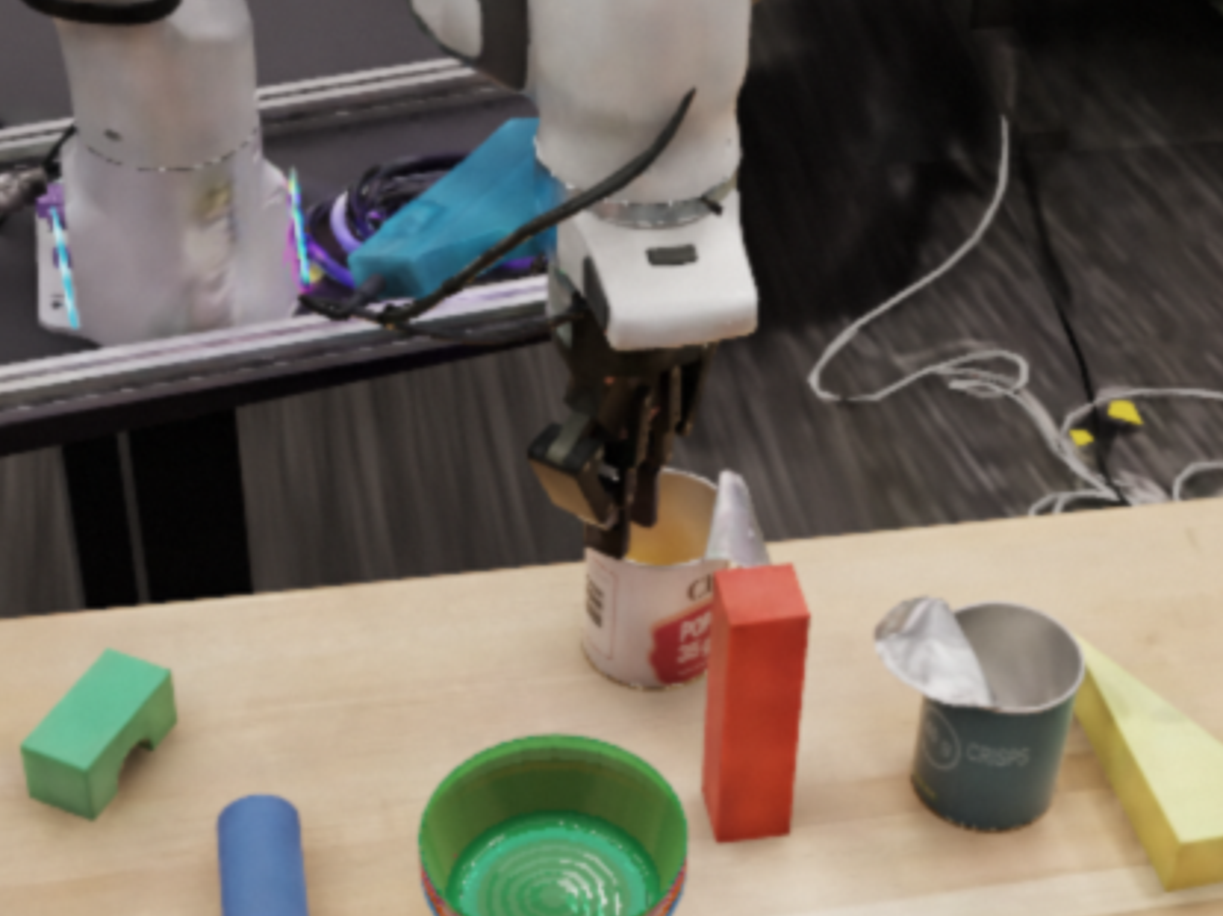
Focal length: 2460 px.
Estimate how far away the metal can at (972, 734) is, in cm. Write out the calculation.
Physical size ≈ 11.3 cm
Opposite edges: (966, 829), (982, 601)
Size in the image = √((982 − 966)² + (829 − 601)²) = 229 px
Depth = focal length × physical size / size in the image = 2460 × 11.3 / 229 = 121.4 cm
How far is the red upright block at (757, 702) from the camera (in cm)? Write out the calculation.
Physical size ≈ 4.6 cm
Opposite edges: (707, 699), (801, 705)
Size in the image = √((801 − 707)² + (705 − 699)²) = 94 px
Depth = focal length × physical size / size in the image = 2460 × 4.6 / 94 = 120.4 cm
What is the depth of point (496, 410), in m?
3.008
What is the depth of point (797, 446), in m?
2.996
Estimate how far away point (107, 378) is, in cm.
150.6
